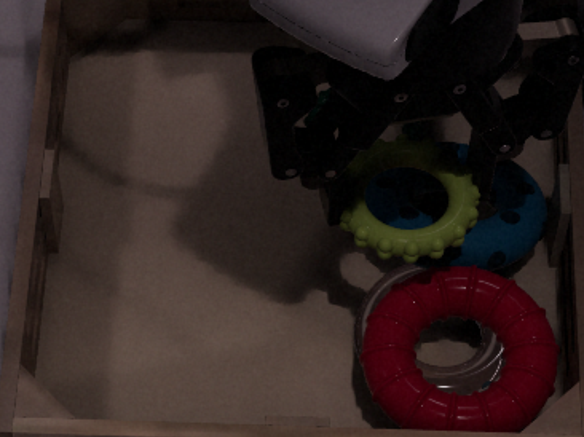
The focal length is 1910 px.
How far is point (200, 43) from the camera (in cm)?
103.7
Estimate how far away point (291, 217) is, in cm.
98.3
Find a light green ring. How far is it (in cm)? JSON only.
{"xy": [428, 238], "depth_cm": 86.1}
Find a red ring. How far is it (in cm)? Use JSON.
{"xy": [396, 374], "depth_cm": 88.3}
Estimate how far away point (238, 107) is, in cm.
101.7
